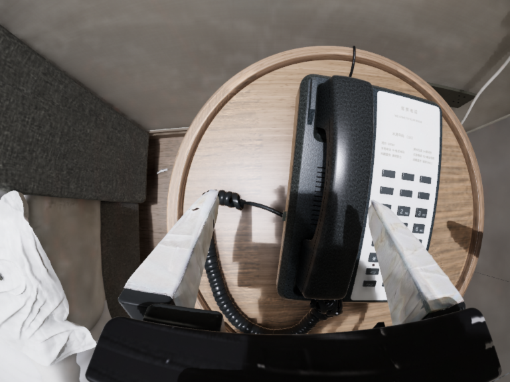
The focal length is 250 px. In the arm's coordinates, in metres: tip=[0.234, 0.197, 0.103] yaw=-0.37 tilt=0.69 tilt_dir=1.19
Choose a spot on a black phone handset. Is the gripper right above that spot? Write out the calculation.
Black phone handset: at (350, 130)
Spot straight below the gripper: (281, 205)
Gap right in the picture ≈ 0.043 m
Gap up in the picture ≈ 0.057 m
Picture right, in the arm's axes = (cos(yaw), sin(yaw)) = (cos(-0.37), sin(-0.37)) = (0.932, -0.362)
Picture up, in the arm's axes = (-sin(yaw), cos(yaw)) = (0.362, 0.932)
Move = gap right * picture right + gap up * picture up = 0.043 * (0.932, -0.362) + 0.057 * (0.362, 0.932) = (0.061, 0.038) m
Target = tip + move = (0.234, 0.197) + (0.061, 0.038) = (0.295, 0.235) m
Length of the move = sqrt(0.061^2 + 0.038^2) = 0.072 m
Lined up (within 0.02 m)? 0.072 >= 0.02, so no
